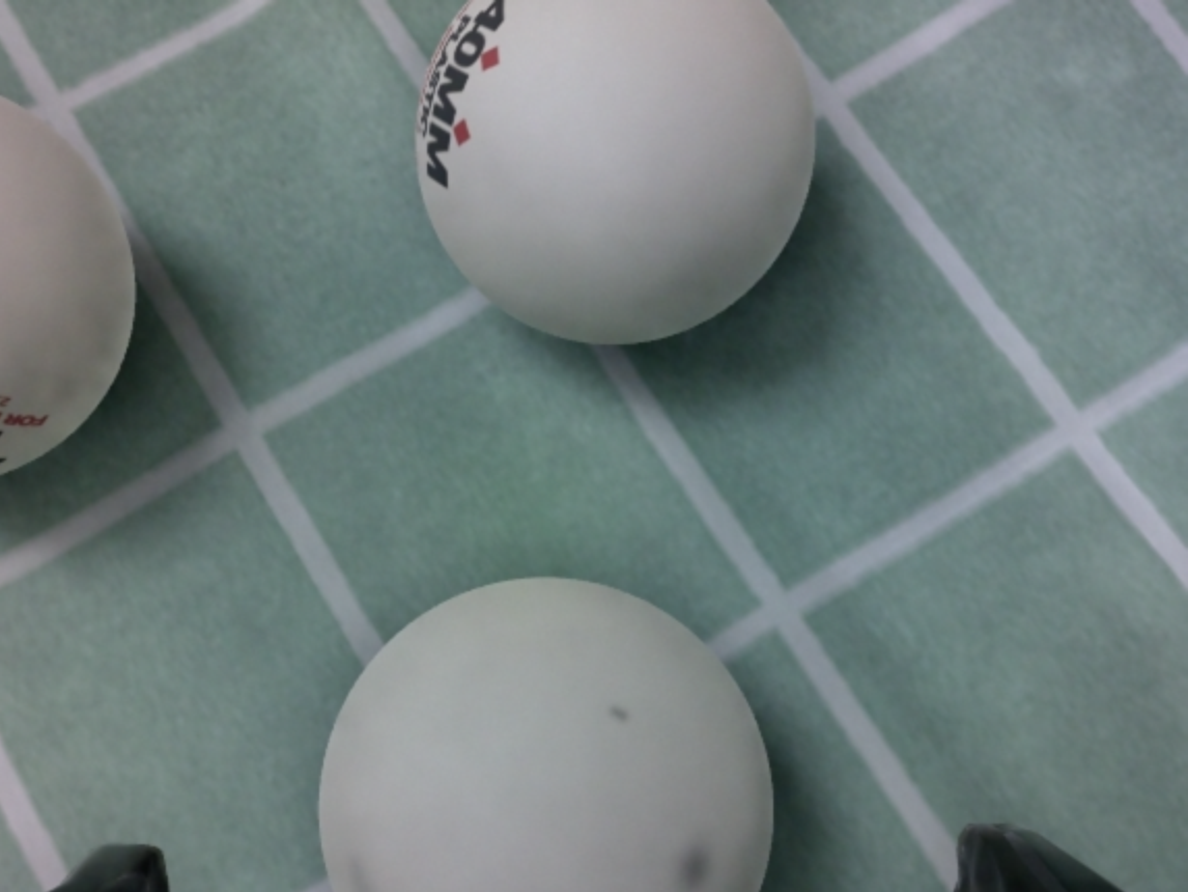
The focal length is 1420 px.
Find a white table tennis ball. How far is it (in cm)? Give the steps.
Position in the image: (564, 135)
Opposite edges: (416, 172), (812, 172)
Apparent size = 812 - 416 = 396 px
True size ≈ 3.8 cm
Distance = focal length × true size / apparent size = 1420 × 3.8 / 396 = 13.6 cm
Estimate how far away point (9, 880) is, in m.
0.145
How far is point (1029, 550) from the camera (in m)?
0.152
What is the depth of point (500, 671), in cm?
11.3
